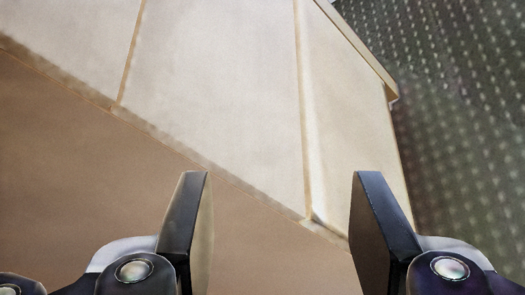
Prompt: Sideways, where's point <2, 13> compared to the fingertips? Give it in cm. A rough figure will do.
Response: The TCP must translate sideways to align with point <2, 13>, by 16 centimeters to the left.

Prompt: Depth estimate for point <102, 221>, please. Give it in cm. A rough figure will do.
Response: Seen from the camera, point <102, 221> lies at a depth of 46 centimeters.

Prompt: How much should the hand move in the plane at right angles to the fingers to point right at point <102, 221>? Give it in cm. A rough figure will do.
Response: Centering the claw on point <102, 221> means moving it 17 centimeters to the left and 18 centimeters down.

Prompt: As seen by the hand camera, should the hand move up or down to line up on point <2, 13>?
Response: To aim directly at point <2, 13>, the end effector must shift, in its own camera frame, up.

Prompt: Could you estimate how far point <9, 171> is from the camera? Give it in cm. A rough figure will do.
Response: Point <9, 171> has a depth from the camera of 38 centimeters.

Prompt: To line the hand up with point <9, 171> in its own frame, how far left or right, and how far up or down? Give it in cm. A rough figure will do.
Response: The alignment correction needed for point <9, 171> in the gripper's own frame is 22 centimeters to the left and 10 centimeters down.

